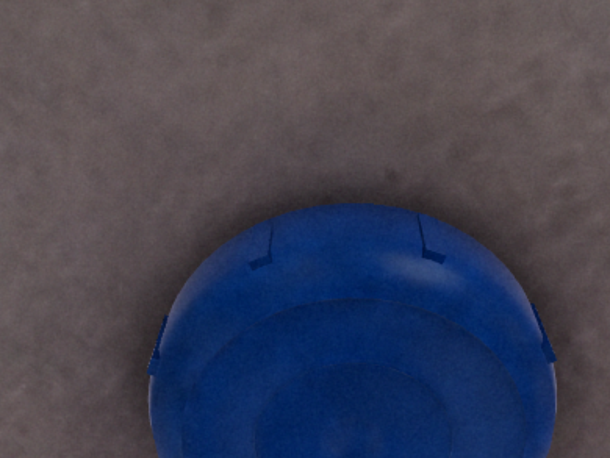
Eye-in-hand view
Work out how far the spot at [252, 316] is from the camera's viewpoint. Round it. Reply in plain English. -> 4 inches.
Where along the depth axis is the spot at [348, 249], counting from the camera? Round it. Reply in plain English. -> Maybe 4 inches.
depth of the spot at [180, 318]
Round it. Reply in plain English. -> 4 inches, roughly.
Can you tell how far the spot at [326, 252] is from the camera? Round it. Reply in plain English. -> It's 4 inches away.
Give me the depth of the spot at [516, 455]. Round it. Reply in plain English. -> I'd say 4 inches.
